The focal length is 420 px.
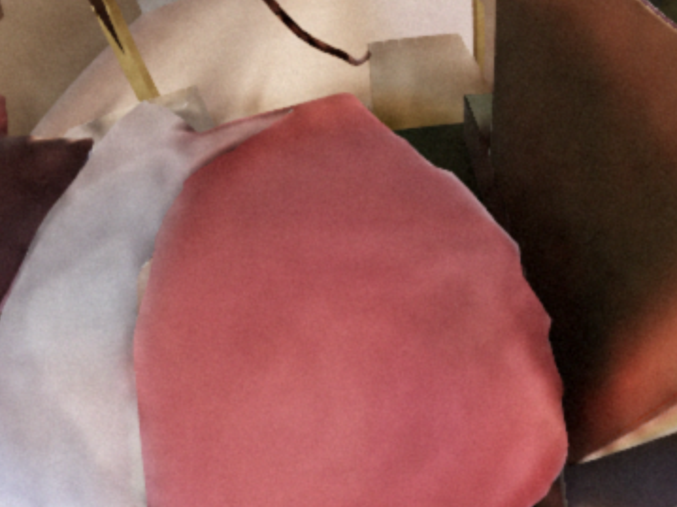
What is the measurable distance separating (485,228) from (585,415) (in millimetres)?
91

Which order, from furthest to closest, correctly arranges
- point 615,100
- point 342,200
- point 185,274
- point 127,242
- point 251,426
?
point 127,242 → point 185,274 → point 342,200 → point 251,426 → point 615,100

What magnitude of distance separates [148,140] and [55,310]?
14.6 cm

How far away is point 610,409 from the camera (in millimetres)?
113

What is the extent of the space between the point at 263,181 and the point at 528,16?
143mm

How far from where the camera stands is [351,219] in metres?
0.137

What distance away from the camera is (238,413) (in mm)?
127

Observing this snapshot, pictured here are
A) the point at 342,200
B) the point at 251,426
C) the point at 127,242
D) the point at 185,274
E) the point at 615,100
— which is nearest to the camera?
the point at 615,100

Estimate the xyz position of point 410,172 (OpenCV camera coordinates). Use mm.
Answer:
(26, -30, 153)

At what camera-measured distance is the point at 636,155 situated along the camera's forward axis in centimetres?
8.9

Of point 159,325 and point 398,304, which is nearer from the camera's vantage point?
point 398,304

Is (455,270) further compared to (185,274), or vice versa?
(185,274)

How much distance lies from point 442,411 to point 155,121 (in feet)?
1.040

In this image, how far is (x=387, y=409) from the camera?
0.113 meters

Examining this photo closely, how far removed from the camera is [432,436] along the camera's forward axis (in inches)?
4.37

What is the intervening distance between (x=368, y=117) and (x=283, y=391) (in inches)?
5.90

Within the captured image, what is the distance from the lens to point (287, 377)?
0.124 meters

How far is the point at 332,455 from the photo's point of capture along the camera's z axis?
0.114 metres

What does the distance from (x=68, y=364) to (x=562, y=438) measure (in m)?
0.239

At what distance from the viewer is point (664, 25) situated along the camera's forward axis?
0.063 meters

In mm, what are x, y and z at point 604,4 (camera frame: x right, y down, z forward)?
(75, -74, 89)

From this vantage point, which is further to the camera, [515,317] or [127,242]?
[127,242]

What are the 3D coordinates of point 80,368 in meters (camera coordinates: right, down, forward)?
(-0.141, 0.060, 0.191)
